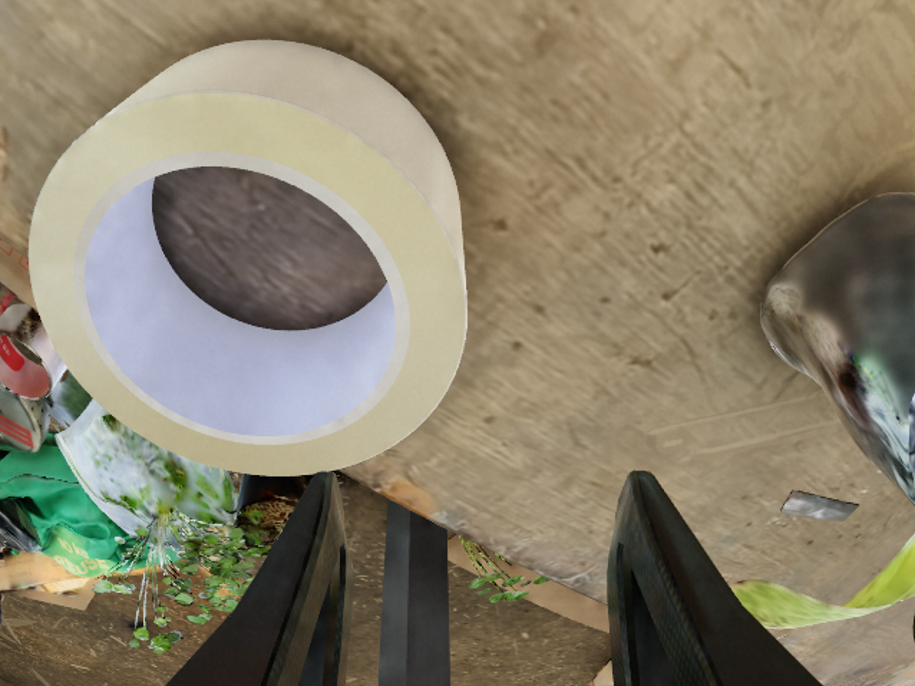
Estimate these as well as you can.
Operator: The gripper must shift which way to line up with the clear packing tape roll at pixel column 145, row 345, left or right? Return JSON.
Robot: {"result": "left"}
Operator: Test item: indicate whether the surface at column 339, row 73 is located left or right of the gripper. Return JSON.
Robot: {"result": "left"}
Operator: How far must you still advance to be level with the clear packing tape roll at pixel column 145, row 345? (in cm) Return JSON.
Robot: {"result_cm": 5.8}
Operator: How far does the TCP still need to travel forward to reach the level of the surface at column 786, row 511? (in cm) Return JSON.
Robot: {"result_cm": 3.6}
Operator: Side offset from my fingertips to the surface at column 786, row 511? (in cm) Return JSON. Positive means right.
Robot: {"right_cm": 10.2}
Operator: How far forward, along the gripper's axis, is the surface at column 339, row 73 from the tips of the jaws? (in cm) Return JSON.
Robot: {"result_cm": 8.6}
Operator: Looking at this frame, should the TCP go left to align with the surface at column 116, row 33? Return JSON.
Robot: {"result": true}
